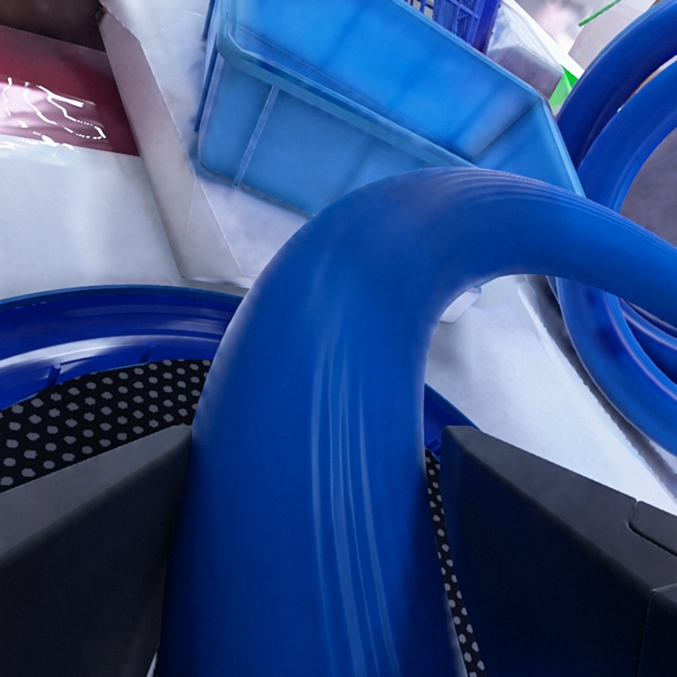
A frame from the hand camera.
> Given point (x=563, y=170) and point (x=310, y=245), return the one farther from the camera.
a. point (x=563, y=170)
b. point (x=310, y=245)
a
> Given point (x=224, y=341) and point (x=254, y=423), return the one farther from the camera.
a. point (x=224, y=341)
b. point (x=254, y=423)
a
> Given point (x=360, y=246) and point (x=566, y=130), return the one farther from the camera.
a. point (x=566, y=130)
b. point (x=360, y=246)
a
